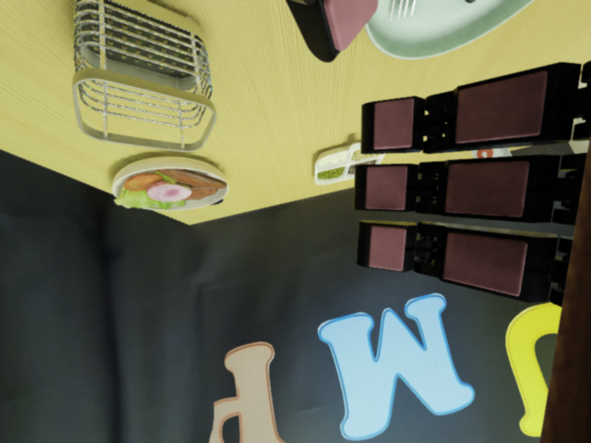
The brown meat at (x=172, y=173) and the wire cutlery holder at (x=174, y=24) are 0.272 m apart.
From the camera's viewpoint, the farther of the round pink food slice at (x=177, y=192) and the brown meat at (x=172, y=173) is the round pink food slice.
In this image, the depth of the white divided tray at (x=326, y=154) is roughly 0.529 m.
The camera sees the surface at (x=568, y=158) at a depth of 0.102 m.
Of the wire cutlery holder at (x=174, y=24) and the orange round slice at (x=138, y=183), the one with the larger depth is the orange round slice.
Depth comparison of the surface at (x=111, y=79) and the surface at (x=462, y=35): the farther is the surface at (x=462, y=35).
The photo places the surface at (x=358, y=250) at a depth of 0.150 m.
distance from the white divided tray at (x=326, y=154) to the round pink food slice at (x=177, y=192) is roughly 0.319 m
